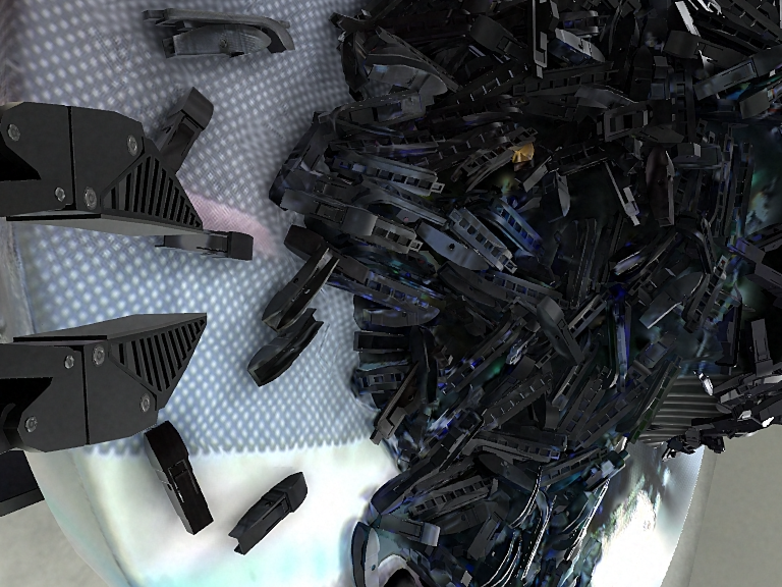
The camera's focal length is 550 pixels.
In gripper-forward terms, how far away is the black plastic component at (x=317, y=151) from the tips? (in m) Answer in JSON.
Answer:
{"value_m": 0.107}
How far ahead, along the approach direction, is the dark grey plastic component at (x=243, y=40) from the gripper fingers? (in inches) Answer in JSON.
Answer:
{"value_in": 2.9}
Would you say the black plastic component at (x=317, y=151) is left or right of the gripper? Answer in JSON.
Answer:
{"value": "right"}
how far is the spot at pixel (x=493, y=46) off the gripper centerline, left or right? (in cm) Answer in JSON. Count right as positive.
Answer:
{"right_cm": 14.0}
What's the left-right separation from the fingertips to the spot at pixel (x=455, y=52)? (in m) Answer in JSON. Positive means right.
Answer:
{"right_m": 0.118}
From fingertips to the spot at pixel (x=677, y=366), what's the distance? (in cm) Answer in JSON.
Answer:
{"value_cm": 38.5}
